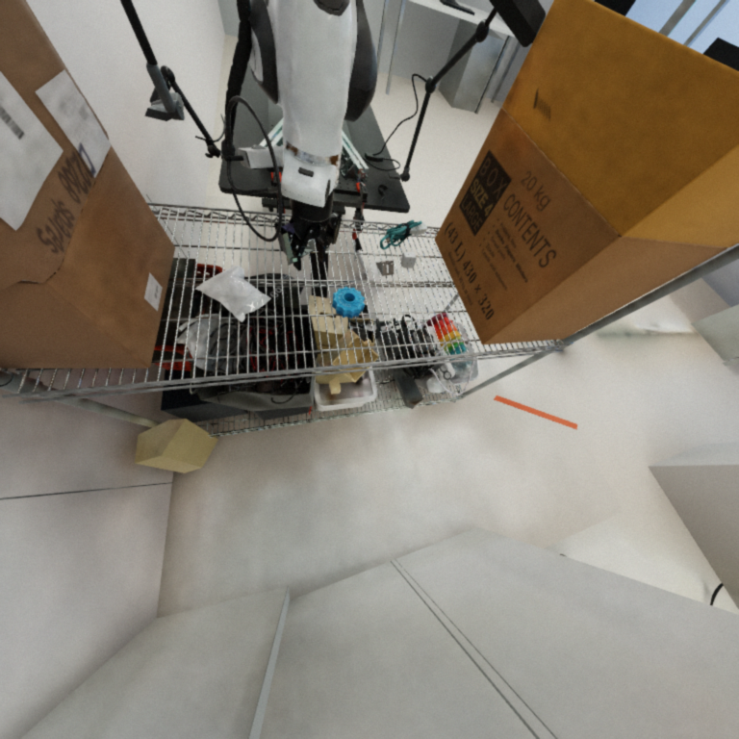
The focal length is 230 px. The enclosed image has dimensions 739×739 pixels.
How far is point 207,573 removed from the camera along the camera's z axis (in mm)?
845

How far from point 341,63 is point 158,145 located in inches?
58.46

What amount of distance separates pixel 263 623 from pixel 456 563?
65.4 cm

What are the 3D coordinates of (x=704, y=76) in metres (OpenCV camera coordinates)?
(0.396, -0.346, 0.267)

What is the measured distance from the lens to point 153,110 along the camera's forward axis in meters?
0.470

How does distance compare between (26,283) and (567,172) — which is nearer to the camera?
(26,283)

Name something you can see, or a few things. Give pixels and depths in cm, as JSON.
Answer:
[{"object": "carton", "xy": [657, 94], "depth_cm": 30.1}, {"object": "white plastic bag", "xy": [241, 301], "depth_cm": 51.9}, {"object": "cardboard box", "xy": [512, 240], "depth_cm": 52.2}, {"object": "blue round ring", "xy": [352, 299], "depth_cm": 59.6}, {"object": "teal coiled cord", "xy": [416, 230], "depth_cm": 74.5}]

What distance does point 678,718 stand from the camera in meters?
0.308

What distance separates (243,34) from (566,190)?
53.8cm

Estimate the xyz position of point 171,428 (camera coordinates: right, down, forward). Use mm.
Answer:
(-647, 194, 739)

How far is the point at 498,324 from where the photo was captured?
0.580 metres

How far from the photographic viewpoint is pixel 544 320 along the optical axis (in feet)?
1.883

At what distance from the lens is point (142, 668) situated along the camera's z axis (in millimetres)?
556

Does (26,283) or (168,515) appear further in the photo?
(168,515)

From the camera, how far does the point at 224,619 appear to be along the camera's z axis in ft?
2.342

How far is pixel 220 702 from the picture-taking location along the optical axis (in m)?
0.440

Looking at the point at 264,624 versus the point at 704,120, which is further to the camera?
the point at 264,624

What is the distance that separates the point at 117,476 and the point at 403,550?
1078 mm
